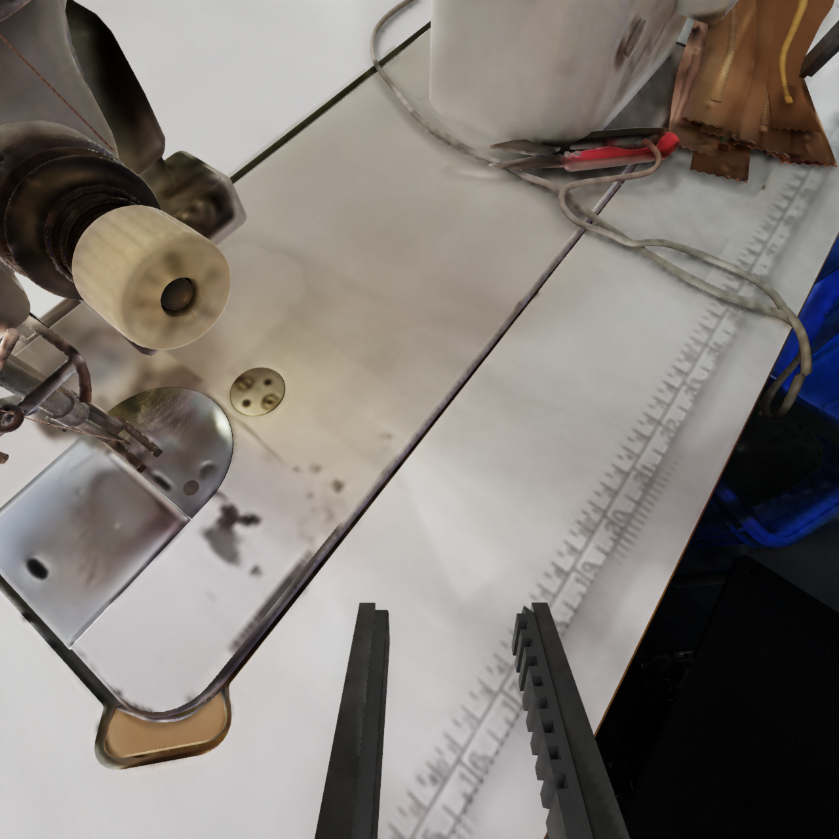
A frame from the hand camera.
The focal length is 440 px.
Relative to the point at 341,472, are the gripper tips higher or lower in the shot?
The gripper tips are lower in the shot.

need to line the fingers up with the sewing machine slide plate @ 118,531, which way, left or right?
left

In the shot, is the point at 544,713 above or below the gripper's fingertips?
In the shot, the point at 544,713 is below the gripper's fingertips.

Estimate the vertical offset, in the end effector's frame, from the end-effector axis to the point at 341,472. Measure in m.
The gripper should go 0.018 metres down.

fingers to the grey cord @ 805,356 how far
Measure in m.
It's 0.207 metres.

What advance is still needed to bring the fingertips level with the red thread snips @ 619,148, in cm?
That'd be 22.7 centimetres.

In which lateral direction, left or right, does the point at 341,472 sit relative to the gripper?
Left for the point at 341,472.

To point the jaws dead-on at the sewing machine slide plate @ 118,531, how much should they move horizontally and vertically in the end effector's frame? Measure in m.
Shift 0.127 metres left and 0.032 metres down.

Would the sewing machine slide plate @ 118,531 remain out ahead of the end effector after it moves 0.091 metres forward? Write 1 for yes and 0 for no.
0

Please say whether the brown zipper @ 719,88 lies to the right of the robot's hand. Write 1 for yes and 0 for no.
1

